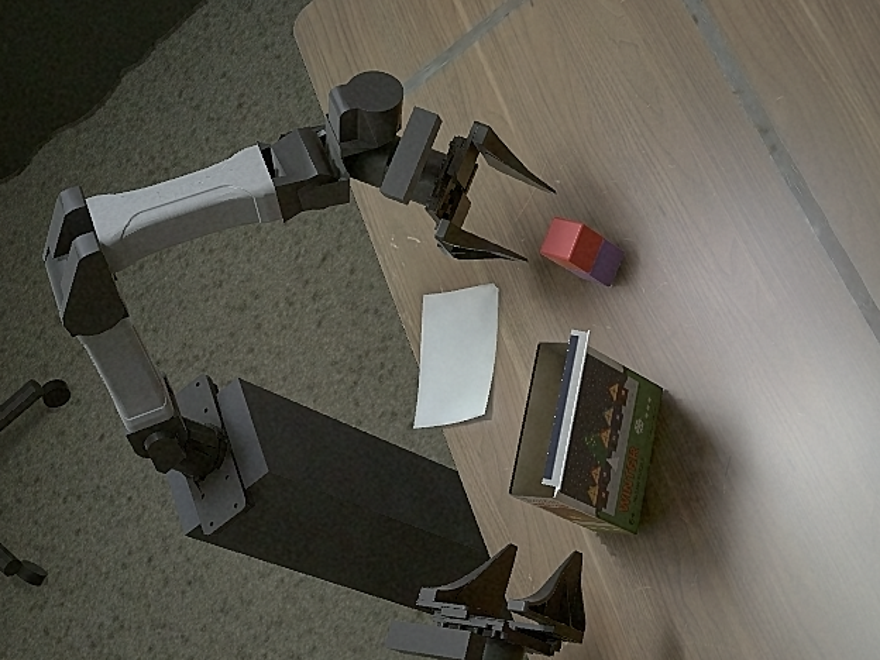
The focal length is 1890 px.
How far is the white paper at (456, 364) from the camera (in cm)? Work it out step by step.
True size ≈ 15.5 cm
Endpoints: (452, 422), (462, 289)
Size in the image = sqrt((462 - 452)^2 + (422 - 289)^2) = 133 px
Depth = focal length * true size / size in the image = 1890 * 15.5 / 133 = 220.3 cm
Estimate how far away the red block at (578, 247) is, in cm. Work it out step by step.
True size ≈ 5.6 cm
Endpoints: (547, 234), (597, 255)
Size in the image = sqrt((597 - 547)^2 + (255 - 234)^2) = 54 px
Depth = focal length * true size / size in the image = 1890 * 5.6 / 54 = 196.0 cm
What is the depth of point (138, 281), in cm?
374.7
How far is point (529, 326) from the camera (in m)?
2.024
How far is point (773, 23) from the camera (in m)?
1.956
